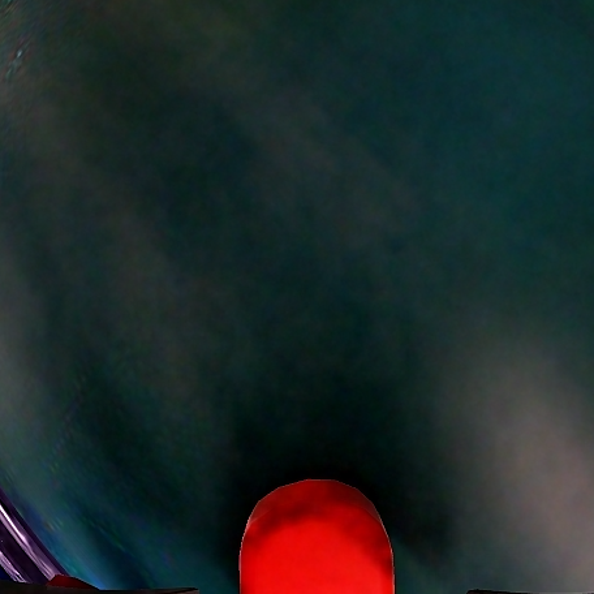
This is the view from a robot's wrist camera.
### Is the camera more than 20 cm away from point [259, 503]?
no

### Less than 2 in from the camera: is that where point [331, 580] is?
no

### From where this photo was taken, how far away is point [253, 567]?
That's 71 mm.

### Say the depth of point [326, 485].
84 mm or so.

